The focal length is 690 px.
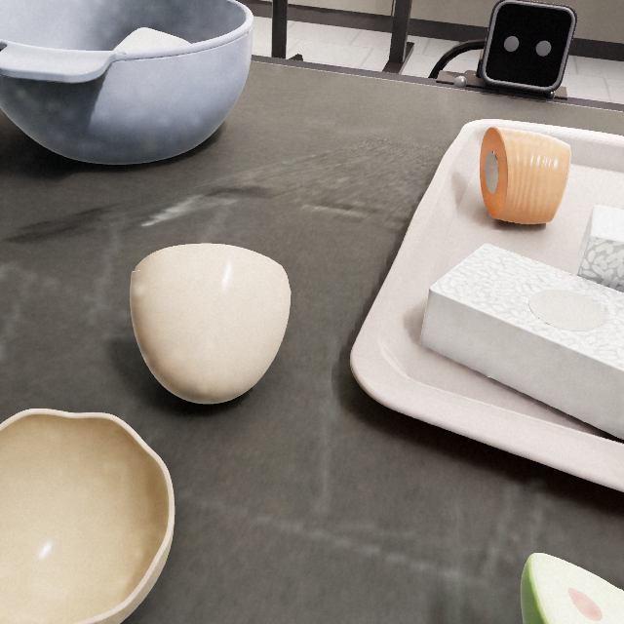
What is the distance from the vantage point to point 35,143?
1.037ft

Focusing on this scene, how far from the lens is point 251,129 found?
0.344 meters

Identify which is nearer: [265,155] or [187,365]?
[187,365]

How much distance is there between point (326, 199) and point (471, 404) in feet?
0.453

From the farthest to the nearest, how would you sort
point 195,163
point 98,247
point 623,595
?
point 195,163 → point 98,247 → point 623,595

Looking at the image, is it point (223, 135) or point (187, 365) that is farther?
point (223, 135)

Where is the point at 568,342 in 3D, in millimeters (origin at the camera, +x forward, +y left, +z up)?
(176, -66, -8)

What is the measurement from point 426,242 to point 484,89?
0.711 ft

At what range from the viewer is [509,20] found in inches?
15.37

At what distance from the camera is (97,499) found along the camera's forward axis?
0.146 metres

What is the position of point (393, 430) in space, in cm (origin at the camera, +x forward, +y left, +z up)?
(18.2, -2.2, -3.1)

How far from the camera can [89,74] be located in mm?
240

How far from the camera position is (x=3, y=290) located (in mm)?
223

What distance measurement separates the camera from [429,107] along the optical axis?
0.384m

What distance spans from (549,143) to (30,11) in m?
0.248

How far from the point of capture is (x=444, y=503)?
16.3 cm

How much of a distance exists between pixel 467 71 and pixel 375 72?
0.066m
